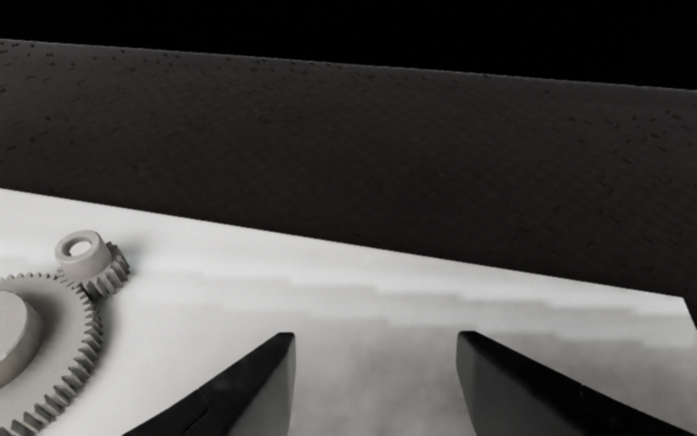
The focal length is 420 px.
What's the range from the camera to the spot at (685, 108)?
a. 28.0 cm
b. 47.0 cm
a

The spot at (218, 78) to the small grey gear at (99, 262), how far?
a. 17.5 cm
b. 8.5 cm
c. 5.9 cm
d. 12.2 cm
a

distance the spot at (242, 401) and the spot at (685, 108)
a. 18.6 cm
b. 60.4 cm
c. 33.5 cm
c

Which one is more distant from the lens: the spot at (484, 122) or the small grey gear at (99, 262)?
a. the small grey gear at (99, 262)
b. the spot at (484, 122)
b

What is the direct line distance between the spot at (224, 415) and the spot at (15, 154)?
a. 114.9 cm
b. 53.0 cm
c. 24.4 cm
c

